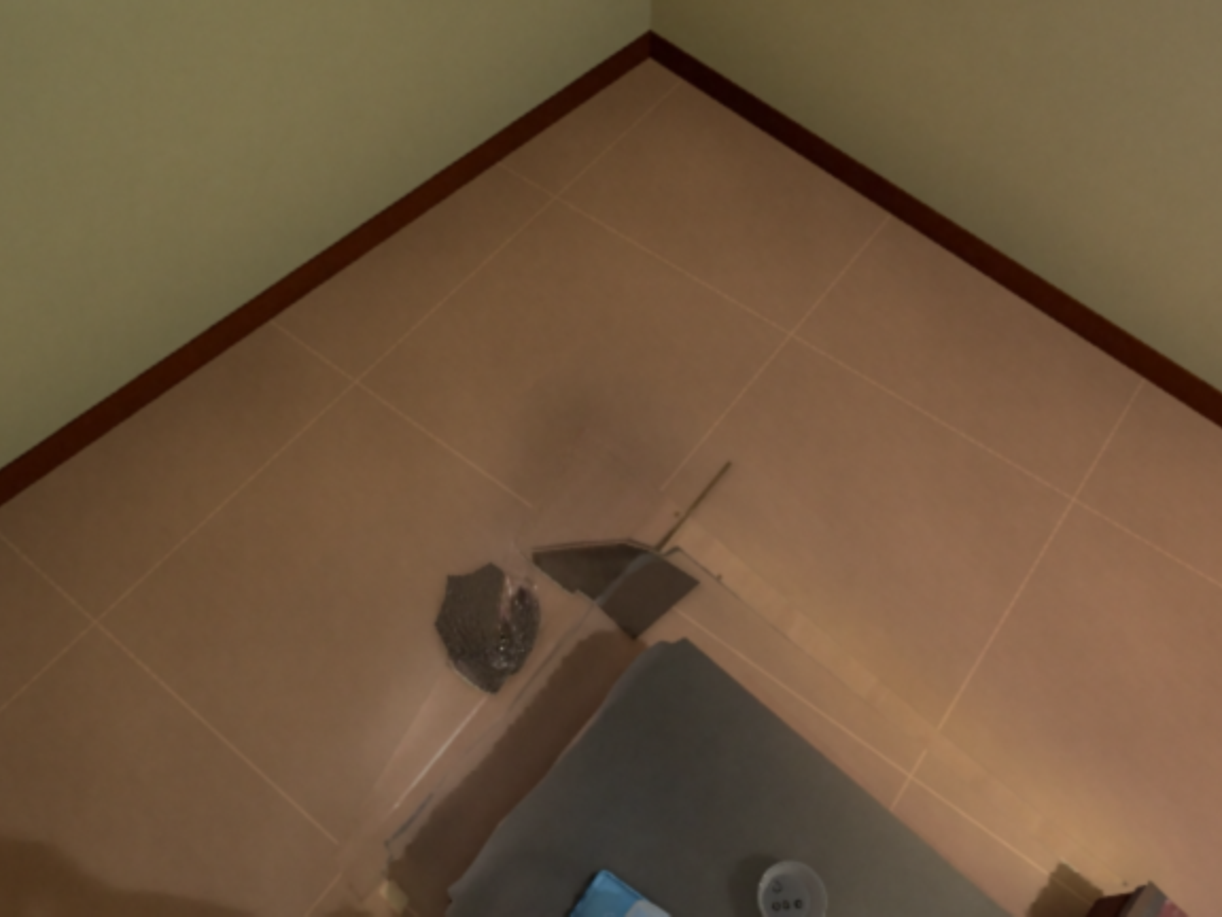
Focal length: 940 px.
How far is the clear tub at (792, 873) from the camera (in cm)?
161.7
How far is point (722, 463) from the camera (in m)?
2.27
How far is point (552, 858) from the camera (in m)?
1.69
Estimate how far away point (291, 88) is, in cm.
208.4
